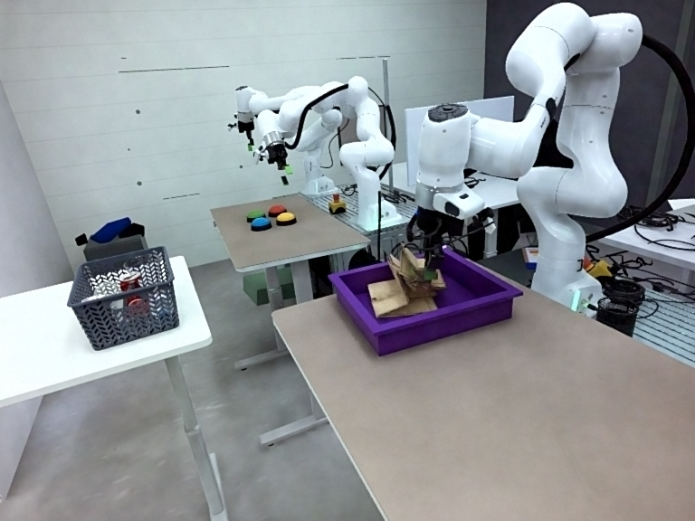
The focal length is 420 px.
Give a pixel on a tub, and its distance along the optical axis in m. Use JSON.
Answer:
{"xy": [468, 292], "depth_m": 1.040}

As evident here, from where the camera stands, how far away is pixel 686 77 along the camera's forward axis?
0.919 m

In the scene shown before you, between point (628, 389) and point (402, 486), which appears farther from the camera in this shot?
point (628, 389)

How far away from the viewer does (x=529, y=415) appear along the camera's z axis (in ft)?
2.162

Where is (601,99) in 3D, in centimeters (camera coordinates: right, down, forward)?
(57.6, -36.7, 94.5)

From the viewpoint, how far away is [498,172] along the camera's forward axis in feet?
2.471

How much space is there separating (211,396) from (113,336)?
4.033ft

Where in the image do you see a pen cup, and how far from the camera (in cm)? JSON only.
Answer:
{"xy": [623, 326], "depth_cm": 97.4}

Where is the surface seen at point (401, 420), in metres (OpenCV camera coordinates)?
(0.087, 0.259, 0.675)

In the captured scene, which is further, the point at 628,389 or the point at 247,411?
the point at 247,411

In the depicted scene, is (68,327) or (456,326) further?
(68,327)

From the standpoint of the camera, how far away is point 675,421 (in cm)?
62.4

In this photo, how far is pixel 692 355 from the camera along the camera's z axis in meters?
0.962

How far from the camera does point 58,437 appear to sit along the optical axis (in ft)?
6.296

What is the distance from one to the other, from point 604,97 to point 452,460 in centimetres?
85.9

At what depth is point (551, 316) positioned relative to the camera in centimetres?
91.6

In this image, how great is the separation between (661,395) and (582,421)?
0.155m

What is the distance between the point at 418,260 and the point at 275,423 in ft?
4.092

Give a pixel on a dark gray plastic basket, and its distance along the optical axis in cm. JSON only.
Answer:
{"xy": [74, 301], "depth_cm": 94.6}

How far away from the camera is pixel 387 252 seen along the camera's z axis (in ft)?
6.696
